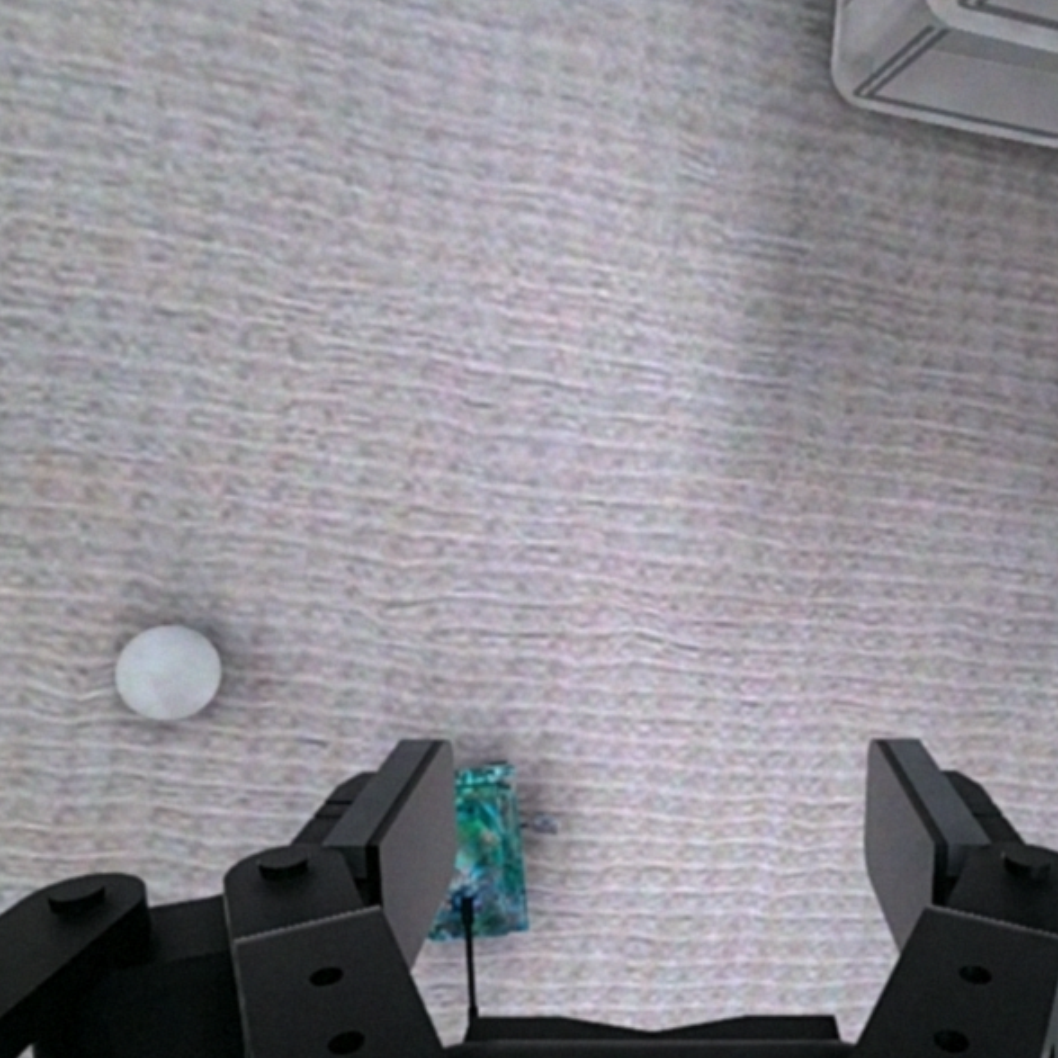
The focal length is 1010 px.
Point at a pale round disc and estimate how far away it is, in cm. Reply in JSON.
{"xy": [170, 679], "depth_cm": 25.6}
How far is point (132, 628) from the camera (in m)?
0.27
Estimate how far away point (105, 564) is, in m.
0.27
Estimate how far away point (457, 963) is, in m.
0.31
